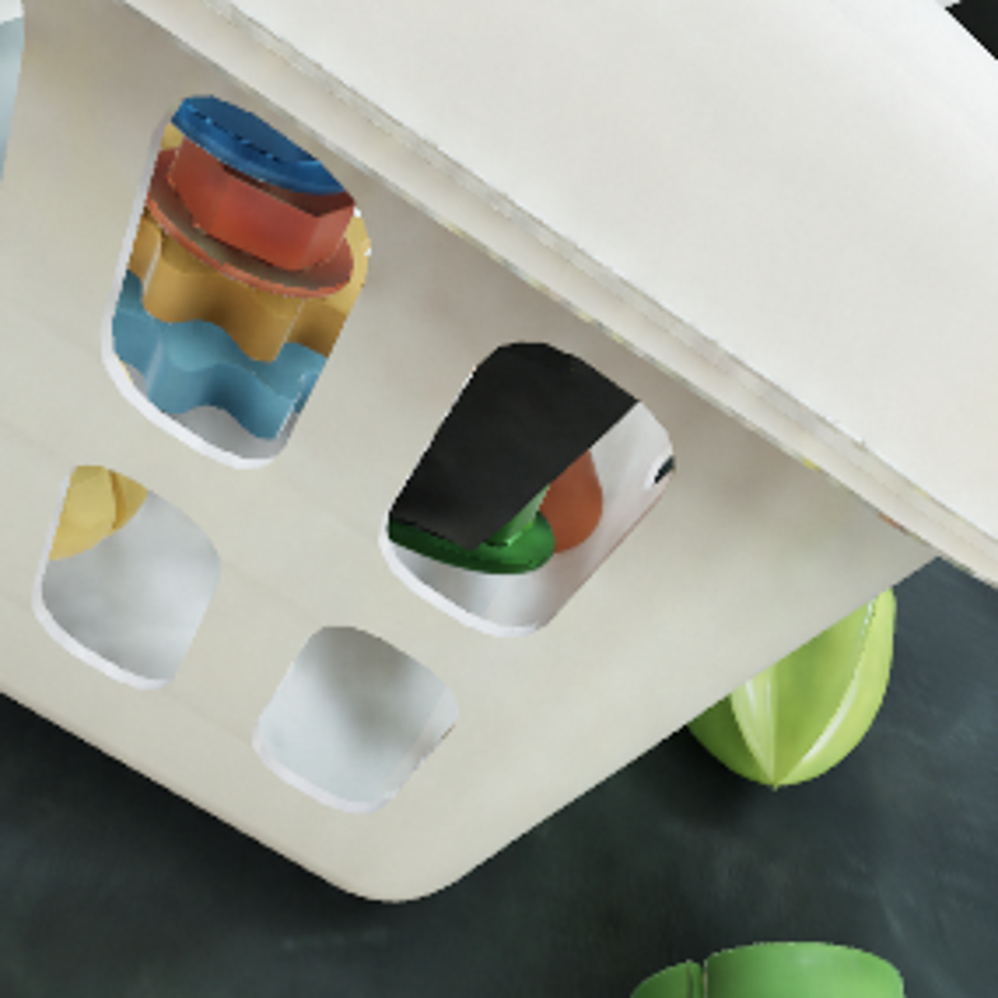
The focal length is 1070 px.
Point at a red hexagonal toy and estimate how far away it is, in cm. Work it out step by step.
Position in the image: (285, 257)
Edge pixels: (232, 280), (266, 182)
Size in the image = √((266 − 232)² + (280 − 182)²) = 104 px
Physical size ≈ 1.5 cm
Distance = focal length × physical size / size in the image = 1070 × 1.5 / 104 = 15.4 cm
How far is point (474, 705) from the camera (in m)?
0.10
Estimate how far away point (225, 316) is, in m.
0.17
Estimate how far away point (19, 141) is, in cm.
7.2
